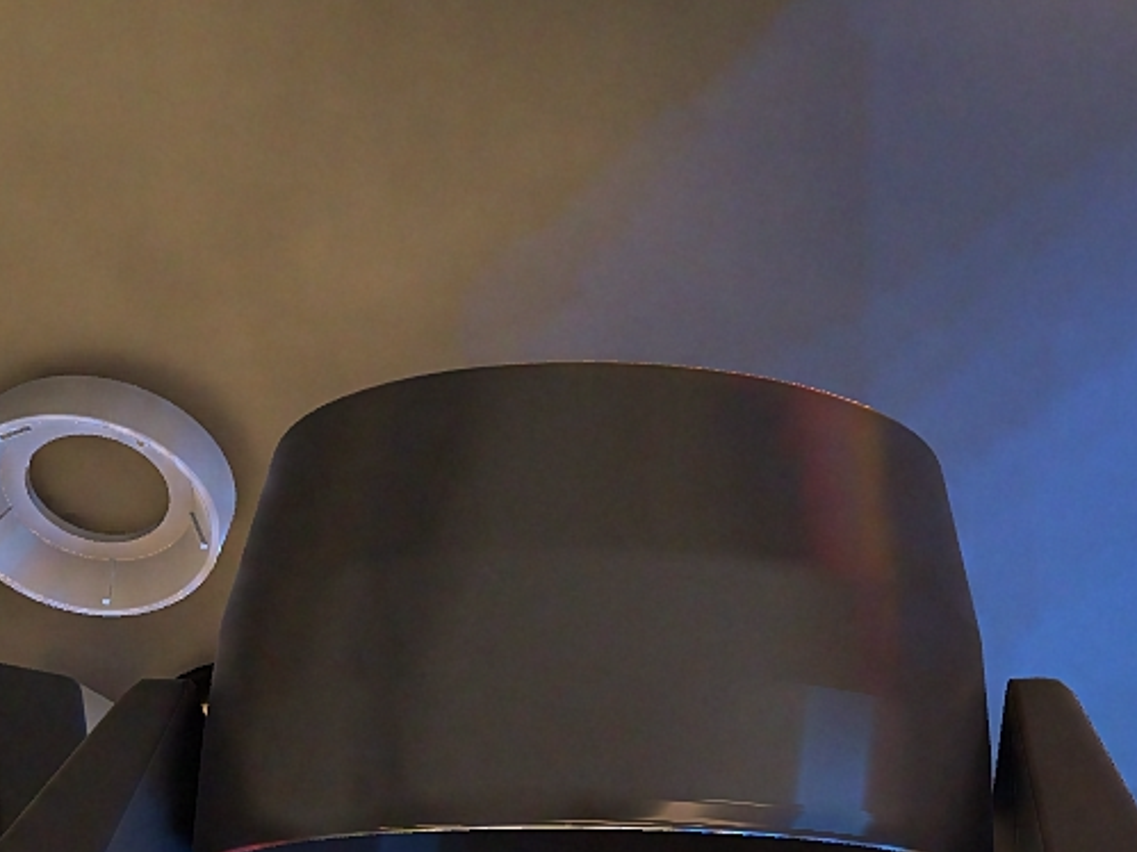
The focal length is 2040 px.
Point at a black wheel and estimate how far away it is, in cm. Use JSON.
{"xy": [516, 705], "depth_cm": 9.3}
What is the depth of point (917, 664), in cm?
10.2
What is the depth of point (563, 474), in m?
0.099
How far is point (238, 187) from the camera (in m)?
0.268
